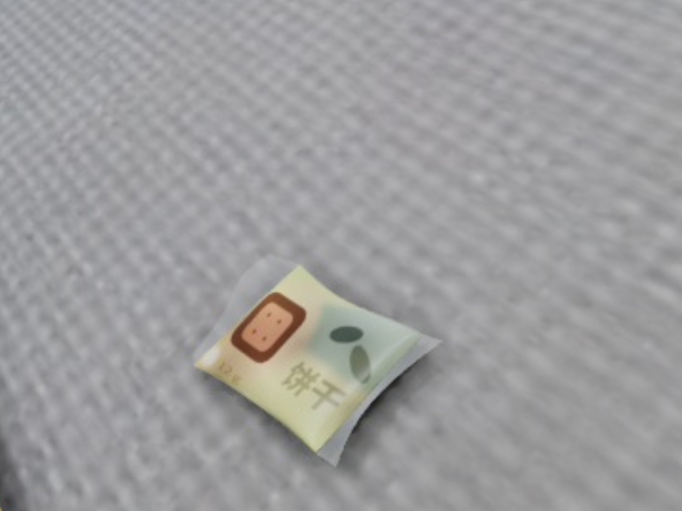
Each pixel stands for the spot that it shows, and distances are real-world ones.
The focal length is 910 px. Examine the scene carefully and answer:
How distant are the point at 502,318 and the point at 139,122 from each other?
18.9cm

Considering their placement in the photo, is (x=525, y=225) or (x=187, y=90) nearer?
(x=525, y=225)

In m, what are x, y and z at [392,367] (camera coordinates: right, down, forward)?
(0.013, 0.029, 0.237)

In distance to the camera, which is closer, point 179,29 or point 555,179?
point 555,179

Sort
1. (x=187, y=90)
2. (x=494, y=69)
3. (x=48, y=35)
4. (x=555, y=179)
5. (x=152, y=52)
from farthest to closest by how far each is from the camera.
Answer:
(x=48, y=35) → (x=152, y=52) → (x=187, y=90) → (x=494, y=69) → (x=555, y=179)

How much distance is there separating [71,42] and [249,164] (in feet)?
0.526

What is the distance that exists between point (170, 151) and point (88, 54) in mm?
103

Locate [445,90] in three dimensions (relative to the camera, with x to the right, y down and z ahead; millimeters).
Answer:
(35, -55, 304)

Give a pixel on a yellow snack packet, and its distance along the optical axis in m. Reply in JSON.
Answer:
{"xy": [327, 388], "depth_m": 0.237}

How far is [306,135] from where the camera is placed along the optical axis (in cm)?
31.8

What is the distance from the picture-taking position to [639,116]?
0.867 feet

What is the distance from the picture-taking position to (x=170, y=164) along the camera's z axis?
33.9 centimetres

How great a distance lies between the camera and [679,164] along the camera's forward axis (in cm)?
24.8

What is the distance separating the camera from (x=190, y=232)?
0.310m

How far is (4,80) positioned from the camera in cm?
43.2

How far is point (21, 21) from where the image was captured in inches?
18.28

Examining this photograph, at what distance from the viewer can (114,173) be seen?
13.75 inches

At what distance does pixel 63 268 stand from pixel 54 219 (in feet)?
0.098
